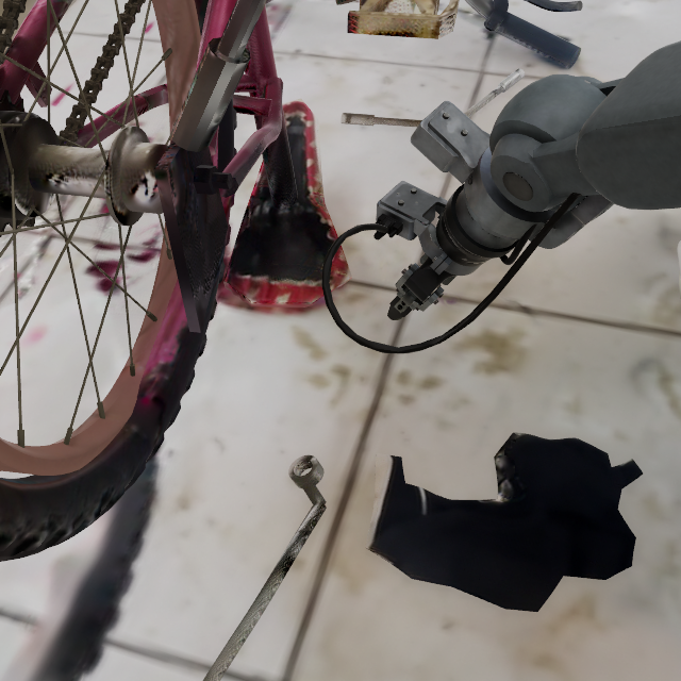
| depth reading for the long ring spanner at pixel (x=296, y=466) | 80 centimetres |
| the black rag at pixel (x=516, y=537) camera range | 74 centimetres |
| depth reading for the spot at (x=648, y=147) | 52 centimetres |
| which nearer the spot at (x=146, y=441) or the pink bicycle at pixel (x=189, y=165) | the pink bicycle at pixel (x=189, y=165) |
